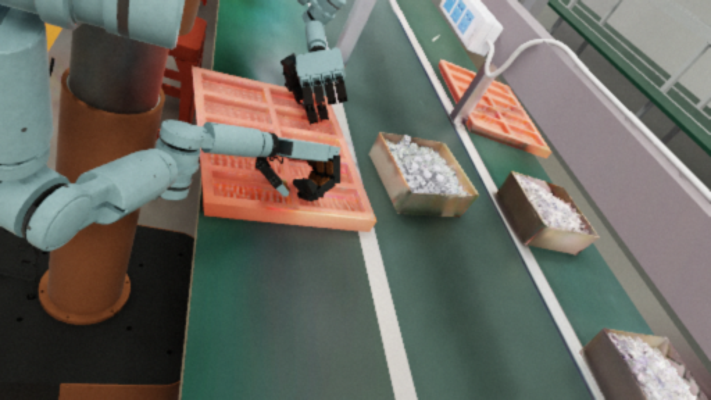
- Which is further into the scene, the grey upright post near column 479, row 79 or the cardboard box near column 389, row 164? Format: JSON
- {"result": "grey upright post"}
- Which is further into the scene, the surface at column 282, row 82 or the surface at column 150, row 363? Format: JSON
- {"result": "surface at column 282, row 82"}
- Which is further into the scene, the surface at column 28, row 364 or the surface at column 396, row 329? Format: JSON
- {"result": "surface at column 28, row 364"}
